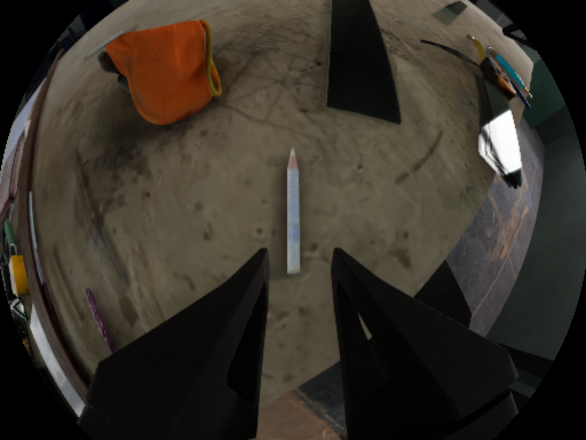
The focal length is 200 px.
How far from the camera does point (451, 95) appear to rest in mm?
159

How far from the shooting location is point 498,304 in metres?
0.892

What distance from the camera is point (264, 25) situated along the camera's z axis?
17.0 cm

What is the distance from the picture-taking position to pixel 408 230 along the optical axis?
0.133 meters

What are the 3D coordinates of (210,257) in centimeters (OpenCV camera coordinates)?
(-5.6, 2.5, 12.8)

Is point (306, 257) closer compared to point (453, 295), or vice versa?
point (306, 257)

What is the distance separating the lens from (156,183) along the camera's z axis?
0.445 feet

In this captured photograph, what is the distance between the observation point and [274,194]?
135 mm

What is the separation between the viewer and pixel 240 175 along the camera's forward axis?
0.137m

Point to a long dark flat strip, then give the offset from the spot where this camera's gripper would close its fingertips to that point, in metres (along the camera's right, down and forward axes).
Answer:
[359, 73], offset (0.059, -0.154, 0.061)

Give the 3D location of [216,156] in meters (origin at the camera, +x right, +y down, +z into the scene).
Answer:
(-0.056, -0.047, 0.139)

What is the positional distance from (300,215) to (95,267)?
7.64 inches

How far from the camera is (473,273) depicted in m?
0.932

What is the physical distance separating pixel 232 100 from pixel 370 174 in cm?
12.7

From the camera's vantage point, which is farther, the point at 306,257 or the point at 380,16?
the point at 380,16

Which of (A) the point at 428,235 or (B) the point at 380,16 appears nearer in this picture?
(A) the point at 428,235

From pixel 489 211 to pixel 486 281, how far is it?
502mm

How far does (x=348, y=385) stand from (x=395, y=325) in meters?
0.044

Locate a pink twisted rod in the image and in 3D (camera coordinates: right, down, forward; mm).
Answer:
(111,343), at (-161, 109, 106)

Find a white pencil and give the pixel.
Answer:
[293, 226]
